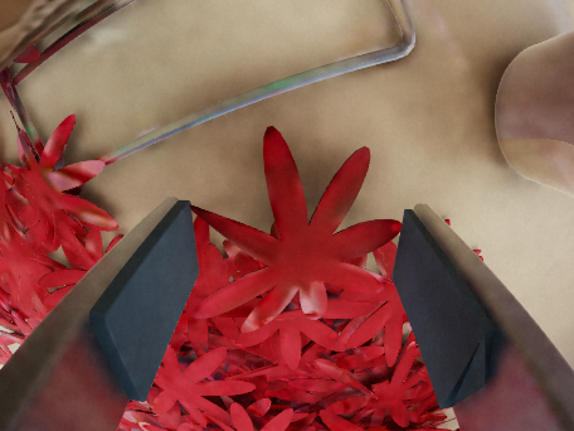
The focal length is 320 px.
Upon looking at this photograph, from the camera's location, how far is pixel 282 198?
0.243ft

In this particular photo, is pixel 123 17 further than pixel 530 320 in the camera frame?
Yes

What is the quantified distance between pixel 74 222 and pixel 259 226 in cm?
7.4

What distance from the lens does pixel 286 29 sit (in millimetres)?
84

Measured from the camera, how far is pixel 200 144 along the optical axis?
0.325ft

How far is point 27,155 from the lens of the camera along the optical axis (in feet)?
0.306

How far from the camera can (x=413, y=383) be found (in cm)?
13.4

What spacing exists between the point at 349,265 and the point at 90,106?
0.100 m

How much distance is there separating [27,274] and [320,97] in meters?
0.152

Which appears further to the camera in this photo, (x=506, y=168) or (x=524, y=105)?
(x=506, y=168)

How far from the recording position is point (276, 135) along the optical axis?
6.9 centimetres

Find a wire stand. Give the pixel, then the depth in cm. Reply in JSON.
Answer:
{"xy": [159, 135], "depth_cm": 9.4}

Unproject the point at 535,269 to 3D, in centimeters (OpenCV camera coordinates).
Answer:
(11.4, 2.5, 11.6)

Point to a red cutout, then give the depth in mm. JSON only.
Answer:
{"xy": [302, 267], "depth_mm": 83}

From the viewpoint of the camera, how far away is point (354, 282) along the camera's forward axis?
3.36 inches

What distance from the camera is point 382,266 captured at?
0.371ft

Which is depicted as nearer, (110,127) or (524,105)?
(524,105)

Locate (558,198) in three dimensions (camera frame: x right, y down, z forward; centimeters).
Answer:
(11.4, -0.7, 10.2)

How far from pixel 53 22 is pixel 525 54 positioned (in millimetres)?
152
